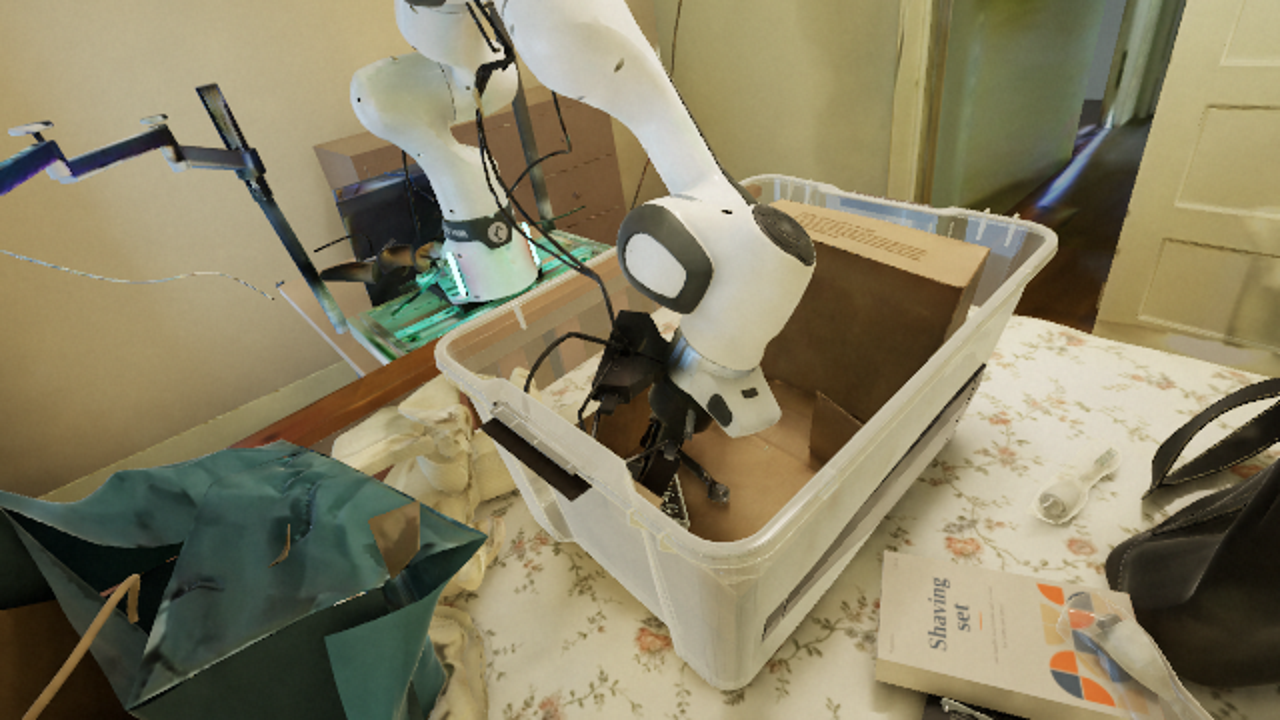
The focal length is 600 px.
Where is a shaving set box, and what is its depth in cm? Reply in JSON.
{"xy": [959, 641], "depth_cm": 49.2}
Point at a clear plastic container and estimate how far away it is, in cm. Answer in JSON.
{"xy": [635, 543], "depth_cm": 51.7}
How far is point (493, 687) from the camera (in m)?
0.565
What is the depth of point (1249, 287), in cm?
162.3
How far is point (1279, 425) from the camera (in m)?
0.628
